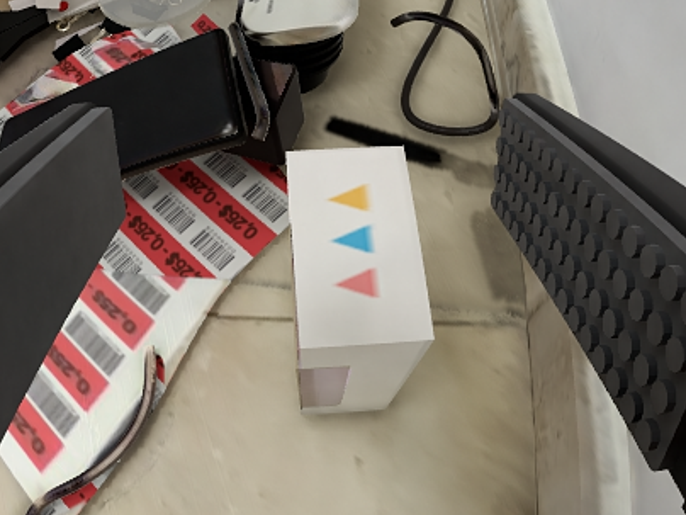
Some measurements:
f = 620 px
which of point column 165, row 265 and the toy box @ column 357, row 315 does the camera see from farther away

point column 165, row 265

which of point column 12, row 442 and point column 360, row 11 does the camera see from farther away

point column 360, row 11

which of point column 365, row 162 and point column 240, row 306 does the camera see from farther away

point column 240, row 306

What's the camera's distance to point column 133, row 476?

around 31.2 centimetres

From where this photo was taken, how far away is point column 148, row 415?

around 32.1 centimetres

